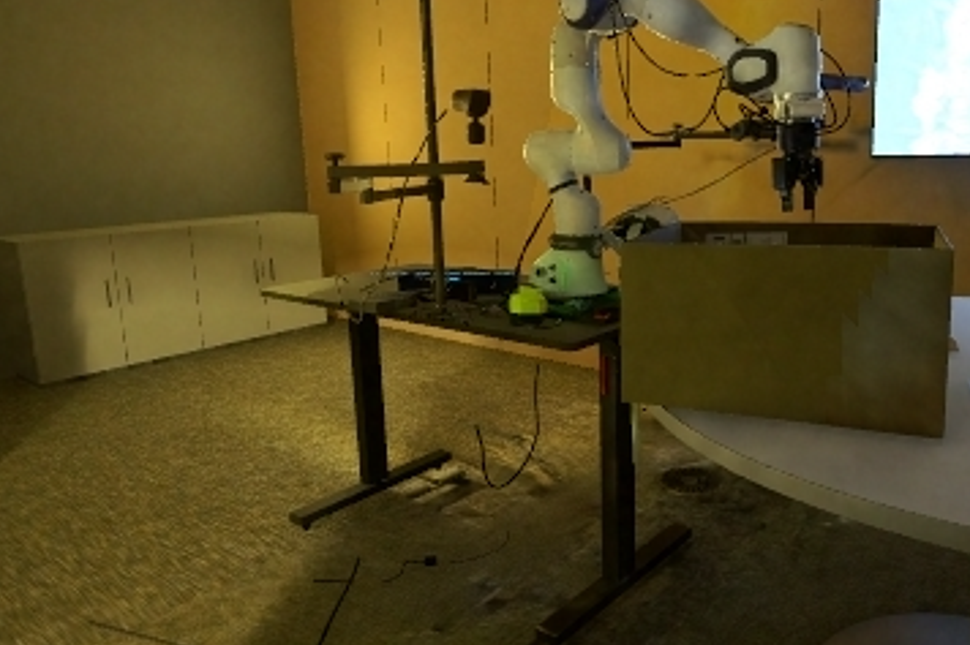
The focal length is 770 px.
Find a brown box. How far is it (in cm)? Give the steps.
Pixel: (856, 319)
Edge pixels: (621, 325), (950, 331)
Apparent size = sqrt((950 - 621)^2 + (331 - 325)^2) = 329 px
True size: about 46.1 cm
Depth = focal length * true size / apparent size = 770 * 46.1 / 329 = 107.9 cm
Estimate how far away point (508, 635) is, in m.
1.805
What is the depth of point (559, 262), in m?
1.815
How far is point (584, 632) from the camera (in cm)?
180.8
